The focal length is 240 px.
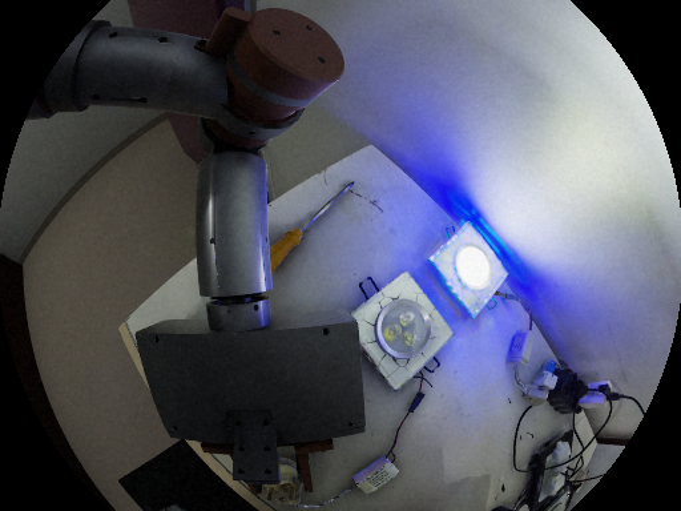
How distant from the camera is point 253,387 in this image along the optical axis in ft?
0.38

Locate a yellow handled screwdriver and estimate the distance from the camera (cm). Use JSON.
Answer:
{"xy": [283, 248], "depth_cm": 21.6}

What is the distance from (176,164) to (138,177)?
285 millimetres

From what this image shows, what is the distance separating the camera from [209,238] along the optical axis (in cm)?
11.6

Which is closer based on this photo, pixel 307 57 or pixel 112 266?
pixel 307 57

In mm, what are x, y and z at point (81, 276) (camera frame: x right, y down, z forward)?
(-1491, 119, 768)

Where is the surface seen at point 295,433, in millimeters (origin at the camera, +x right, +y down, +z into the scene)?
(-28, 113, 120)

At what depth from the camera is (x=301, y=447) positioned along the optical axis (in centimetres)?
12.2

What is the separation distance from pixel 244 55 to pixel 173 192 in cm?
131.9

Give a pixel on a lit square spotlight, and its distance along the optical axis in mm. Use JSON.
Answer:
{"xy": [462, 262], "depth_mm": 237}

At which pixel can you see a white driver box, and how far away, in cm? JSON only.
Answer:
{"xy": [366, 482], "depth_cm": 14.3}

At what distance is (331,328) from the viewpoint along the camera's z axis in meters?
0.13

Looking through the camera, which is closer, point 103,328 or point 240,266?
point 240,266

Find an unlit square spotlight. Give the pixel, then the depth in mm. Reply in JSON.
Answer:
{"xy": [401, 321], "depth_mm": 205}

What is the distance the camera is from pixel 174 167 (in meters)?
1.09

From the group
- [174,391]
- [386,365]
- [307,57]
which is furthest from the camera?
[386,365]

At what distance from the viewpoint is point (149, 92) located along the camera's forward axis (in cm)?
6.6

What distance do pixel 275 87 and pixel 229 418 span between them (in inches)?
7.06

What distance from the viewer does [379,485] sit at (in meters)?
0.14

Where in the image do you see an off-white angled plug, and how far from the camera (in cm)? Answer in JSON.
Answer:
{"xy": [543, 389], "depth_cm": 17.9}

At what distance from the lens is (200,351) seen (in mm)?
113

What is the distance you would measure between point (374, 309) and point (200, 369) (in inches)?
5.89
